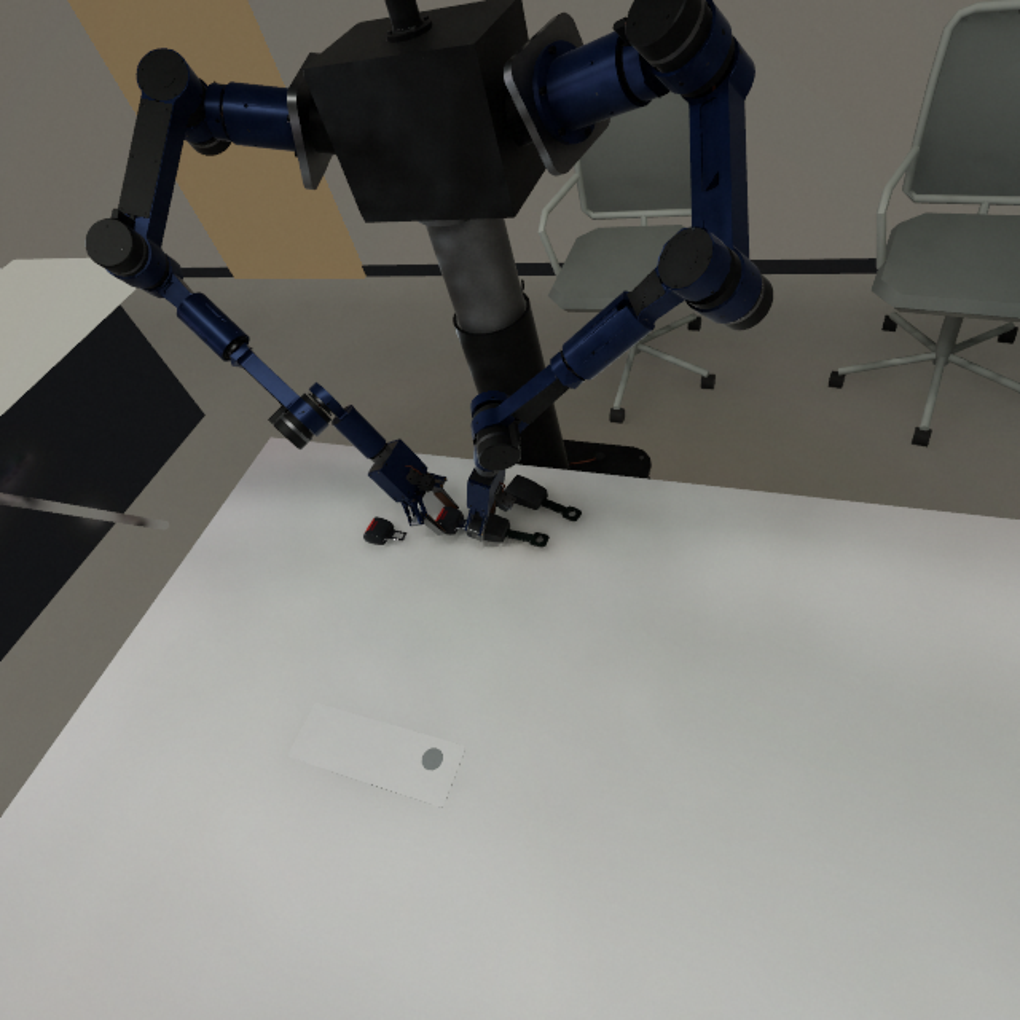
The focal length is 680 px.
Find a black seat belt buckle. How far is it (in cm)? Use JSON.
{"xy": [518, 486], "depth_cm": 132.7}
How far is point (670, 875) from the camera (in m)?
0.879
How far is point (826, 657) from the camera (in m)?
1.012
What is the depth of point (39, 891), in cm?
106.2
